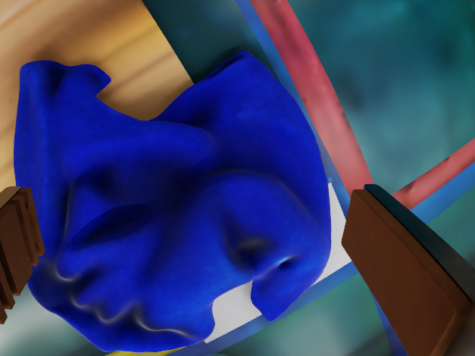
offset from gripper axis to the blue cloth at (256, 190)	right 21 mm, down 10 mm
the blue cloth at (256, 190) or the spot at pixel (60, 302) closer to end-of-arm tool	the blue cloth at (256, 190)
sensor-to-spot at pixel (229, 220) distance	107 mm
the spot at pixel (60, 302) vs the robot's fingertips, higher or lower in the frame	lower
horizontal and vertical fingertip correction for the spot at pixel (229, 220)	right 12 mm, down 18 mm
